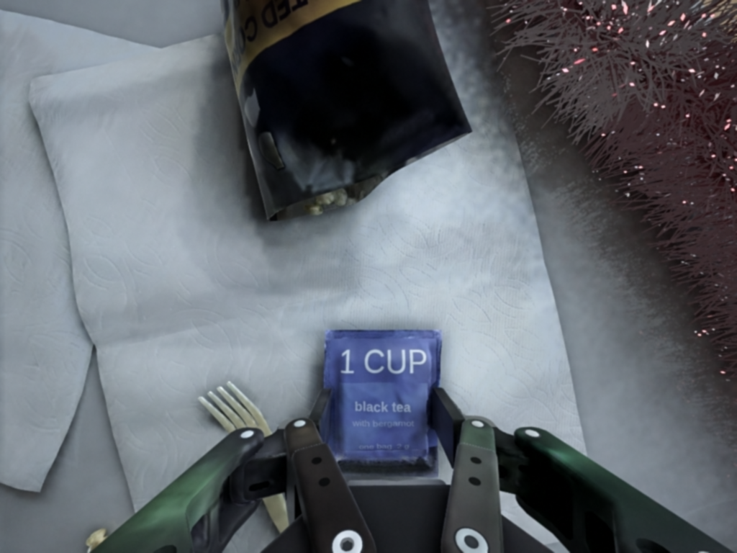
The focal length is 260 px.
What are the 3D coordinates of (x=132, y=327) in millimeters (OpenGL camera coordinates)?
(-146, -31, -162)

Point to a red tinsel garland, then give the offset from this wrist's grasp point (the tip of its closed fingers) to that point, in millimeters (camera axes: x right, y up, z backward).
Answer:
[634, 64], offset (130, 185, 17)

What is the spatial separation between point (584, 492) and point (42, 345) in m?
0.28

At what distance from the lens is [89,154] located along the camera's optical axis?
163 millimetres

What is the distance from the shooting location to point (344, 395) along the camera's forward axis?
0.14m

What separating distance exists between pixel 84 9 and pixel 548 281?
13.39 inches

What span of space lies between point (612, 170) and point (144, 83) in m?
0.30

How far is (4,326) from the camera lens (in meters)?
0.17

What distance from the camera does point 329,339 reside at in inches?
5.81

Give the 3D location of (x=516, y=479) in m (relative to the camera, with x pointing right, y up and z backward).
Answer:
(0.054, -0.074, -0.095)

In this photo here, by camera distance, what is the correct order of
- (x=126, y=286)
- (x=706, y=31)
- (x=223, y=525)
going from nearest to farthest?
(x=223, y=525) → (x=706, y=31) → (x=126, y=286)

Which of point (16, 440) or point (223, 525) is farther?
point (16, 440)

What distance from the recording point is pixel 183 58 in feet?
0.54

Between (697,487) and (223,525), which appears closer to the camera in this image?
(223,525)

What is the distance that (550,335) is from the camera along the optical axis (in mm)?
158

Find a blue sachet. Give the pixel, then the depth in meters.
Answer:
[369, 415], 0.142 meters

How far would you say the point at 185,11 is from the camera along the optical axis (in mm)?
167

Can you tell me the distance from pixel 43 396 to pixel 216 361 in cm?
11.2

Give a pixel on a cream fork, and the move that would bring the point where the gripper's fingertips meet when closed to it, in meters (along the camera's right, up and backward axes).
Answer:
[246, 416], offset (-0.082, -0.010, -0.005)

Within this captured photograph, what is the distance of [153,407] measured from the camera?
16.0cm
